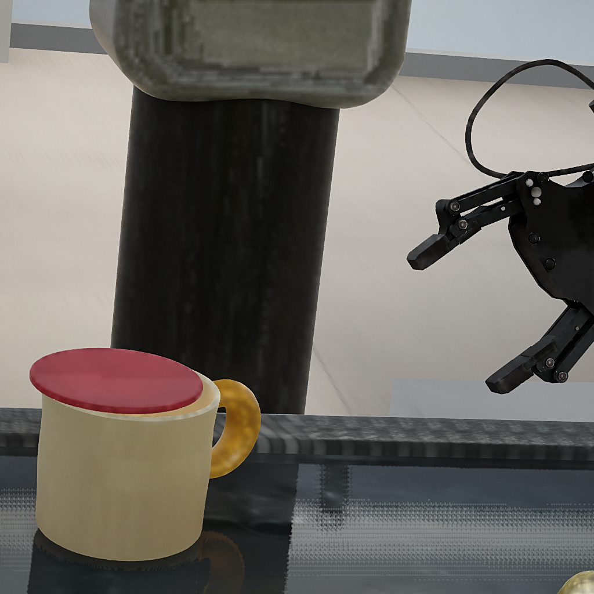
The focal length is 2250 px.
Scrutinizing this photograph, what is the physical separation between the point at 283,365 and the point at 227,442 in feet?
0.632

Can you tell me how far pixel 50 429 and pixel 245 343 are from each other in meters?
0.270

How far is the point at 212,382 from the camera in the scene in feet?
3.857

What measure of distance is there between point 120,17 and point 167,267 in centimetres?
16.0

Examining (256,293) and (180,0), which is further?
(256,293)

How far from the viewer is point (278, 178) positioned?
1.363m

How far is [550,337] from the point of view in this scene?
3.774ft

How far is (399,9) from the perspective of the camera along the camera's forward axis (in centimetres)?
133.9

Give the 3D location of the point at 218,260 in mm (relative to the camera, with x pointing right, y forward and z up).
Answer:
(-48, 1371, 22)

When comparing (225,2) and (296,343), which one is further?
(296,343)

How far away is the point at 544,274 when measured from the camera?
44.99 inches

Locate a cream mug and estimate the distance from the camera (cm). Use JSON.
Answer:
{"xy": [109, 463], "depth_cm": 112.4}

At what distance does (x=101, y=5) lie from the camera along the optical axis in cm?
136.4

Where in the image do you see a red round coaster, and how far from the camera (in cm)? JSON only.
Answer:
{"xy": [140, 394], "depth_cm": 113.6}

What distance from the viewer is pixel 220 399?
3.937ft

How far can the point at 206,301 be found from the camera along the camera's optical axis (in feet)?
4.525

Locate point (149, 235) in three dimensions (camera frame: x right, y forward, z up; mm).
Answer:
(-90, 1384, 38)

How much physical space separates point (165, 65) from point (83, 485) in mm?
292

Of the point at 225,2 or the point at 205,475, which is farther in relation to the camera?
the point at 225,2
